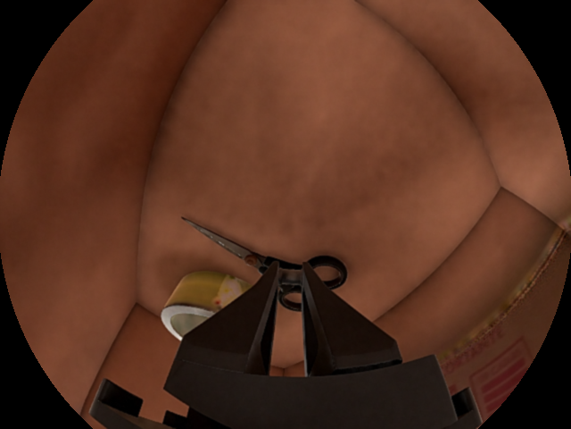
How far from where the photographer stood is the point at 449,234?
13.1 cm

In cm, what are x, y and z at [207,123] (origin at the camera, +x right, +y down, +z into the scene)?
(-4.6, -5.3, 10.2)

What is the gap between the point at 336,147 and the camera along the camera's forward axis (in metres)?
0.106

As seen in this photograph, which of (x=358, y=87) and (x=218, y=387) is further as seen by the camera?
(x=358, y=87)

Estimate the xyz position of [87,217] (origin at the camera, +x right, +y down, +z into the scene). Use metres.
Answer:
(-0.105, 0.002, 0.068)

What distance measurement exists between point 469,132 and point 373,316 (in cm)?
19.8

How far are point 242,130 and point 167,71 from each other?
0.189ft

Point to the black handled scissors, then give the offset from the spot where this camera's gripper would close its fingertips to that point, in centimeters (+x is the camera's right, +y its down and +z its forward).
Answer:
(247, 256), offset (-3.0, -0.2, 2.3)

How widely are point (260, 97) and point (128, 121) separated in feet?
0.238

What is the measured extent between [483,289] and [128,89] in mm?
261

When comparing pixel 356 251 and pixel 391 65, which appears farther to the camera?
pixel 356 251

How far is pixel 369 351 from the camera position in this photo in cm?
3.8

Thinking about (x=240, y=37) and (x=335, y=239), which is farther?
(x=335, y=239)

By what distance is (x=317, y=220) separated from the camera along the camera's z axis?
12.9 cm

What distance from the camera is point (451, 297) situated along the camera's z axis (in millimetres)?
120

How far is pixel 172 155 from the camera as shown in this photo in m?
0.111

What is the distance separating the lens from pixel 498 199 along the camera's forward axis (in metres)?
0.107

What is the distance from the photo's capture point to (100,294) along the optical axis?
0.100 m
